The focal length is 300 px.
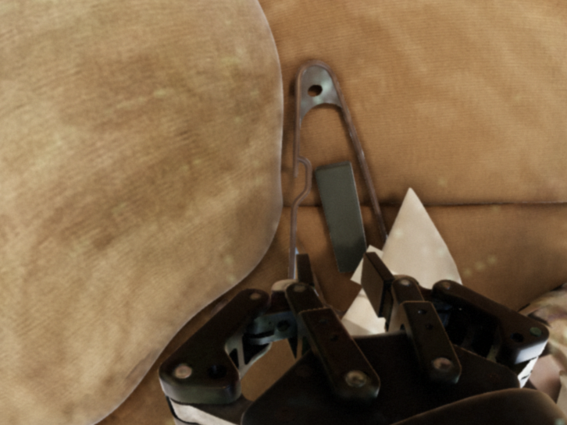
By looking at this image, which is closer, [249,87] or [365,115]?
[249,87]

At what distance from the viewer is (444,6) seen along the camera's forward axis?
0.666 feet

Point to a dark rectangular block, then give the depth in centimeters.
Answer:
(337, 182), 32.8 centimeters

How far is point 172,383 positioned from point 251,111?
0.182m

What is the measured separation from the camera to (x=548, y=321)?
0.232 m

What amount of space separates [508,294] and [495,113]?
0.278 m

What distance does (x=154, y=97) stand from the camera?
146 millimetres

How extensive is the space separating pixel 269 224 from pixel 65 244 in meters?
0.208

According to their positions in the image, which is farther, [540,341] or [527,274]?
[527,274]

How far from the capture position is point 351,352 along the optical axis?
76mm

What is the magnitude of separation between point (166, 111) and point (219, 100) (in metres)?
0.039

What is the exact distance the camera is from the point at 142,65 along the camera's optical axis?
5.34 inches

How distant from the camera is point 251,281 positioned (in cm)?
35.5

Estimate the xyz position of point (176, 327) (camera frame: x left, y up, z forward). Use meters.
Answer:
(0.101, -0.111, 0.257)

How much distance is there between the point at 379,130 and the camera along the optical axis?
299mm

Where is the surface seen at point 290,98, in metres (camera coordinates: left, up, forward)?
(-0.008, 0.119, 0.294)

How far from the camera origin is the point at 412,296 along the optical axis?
0.110 meters

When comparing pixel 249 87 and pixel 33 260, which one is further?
pixel 249 87
